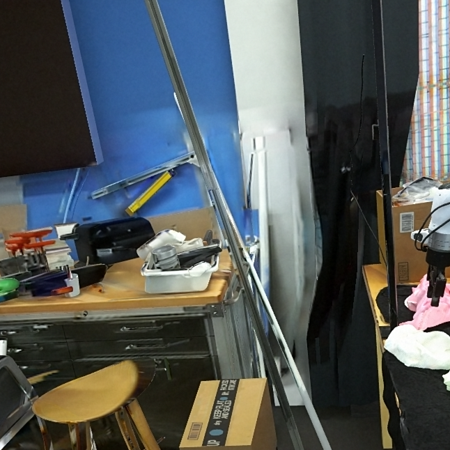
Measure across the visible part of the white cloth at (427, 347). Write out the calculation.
Physical span ≈ 11.1 cm
Edge pixels: (423, 367), (431, 331)
Span in pixels = sqrt((431 - 423)^2 + (367 - 331)^2) = 37 px
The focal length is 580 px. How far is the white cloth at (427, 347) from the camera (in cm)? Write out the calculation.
Depth = focal length * physical span / span in pixels = 580 * 11.1 / 37 = 174.0 cm
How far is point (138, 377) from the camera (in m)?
2.068
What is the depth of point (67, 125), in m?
2.722
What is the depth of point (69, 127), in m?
2.722
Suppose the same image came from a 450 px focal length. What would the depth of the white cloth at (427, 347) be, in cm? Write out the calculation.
Depth = focal length * physical span / span in pixels = 450 * 11.1 / 37 = 135.0 cm
